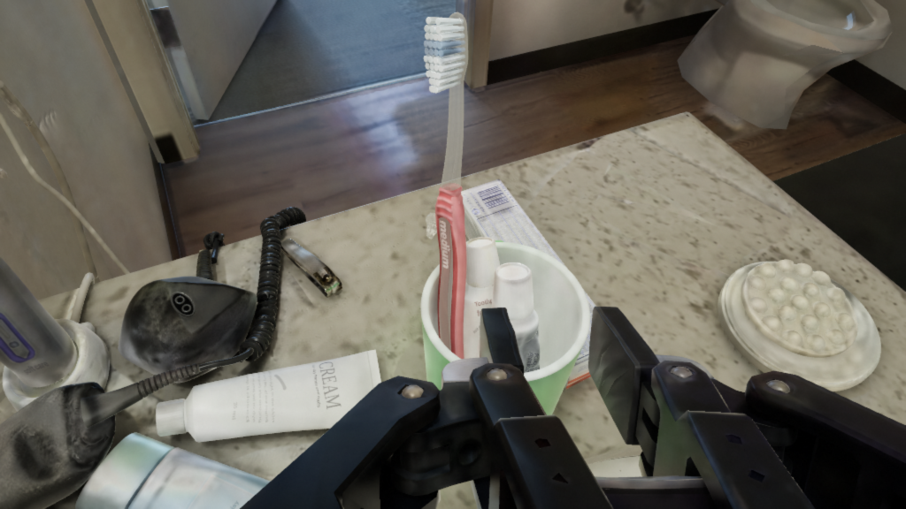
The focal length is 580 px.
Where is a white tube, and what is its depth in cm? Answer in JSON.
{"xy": [270, 402], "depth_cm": 29.5}
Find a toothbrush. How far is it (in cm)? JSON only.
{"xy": [449, 56], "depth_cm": 22.1}
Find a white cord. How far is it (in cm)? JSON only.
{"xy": [103, 244], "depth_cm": 49.0}
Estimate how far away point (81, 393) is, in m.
0.280
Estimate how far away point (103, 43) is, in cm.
143.2
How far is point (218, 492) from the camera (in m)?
0.271
